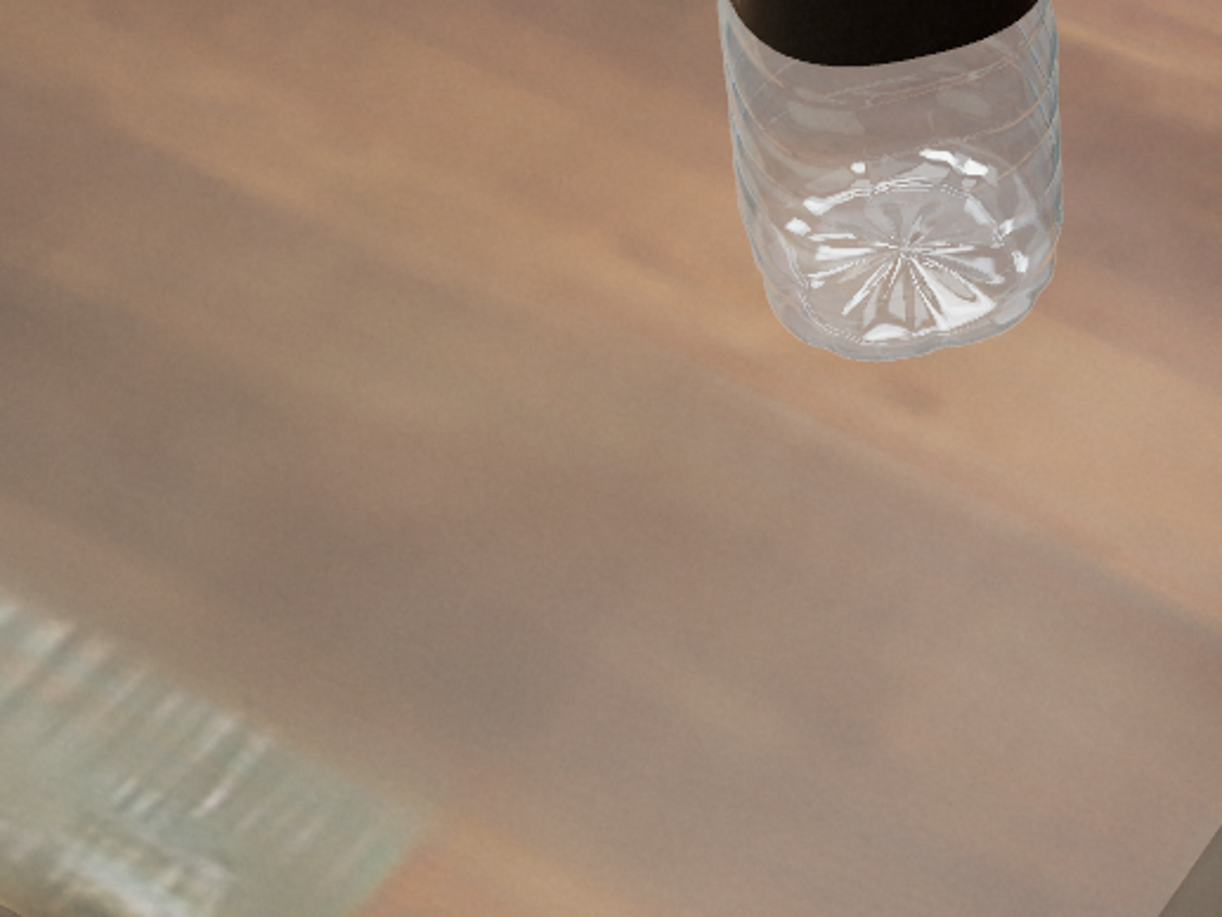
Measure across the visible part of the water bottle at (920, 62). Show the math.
Real size ≈ 5.9 cm
Opposite edges: (725, 77), (1058, 53)
Apparent size = √((1058 − 725)² + (77 − 53)²) = 334 px
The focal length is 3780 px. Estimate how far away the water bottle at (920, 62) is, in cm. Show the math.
Depth = focal length × real size ÷ apparent size = 3780 × 5.9 ÷ 334 = 66.8 cm
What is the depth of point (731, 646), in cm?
66.7
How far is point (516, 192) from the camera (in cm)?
74.4
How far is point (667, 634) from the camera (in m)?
0.669
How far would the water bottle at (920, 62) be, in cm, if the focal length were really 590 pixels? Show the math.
Depth = focal length × real size ÷ apparent size = 590 × 5.9 ÷ 334 = 10.4 cm
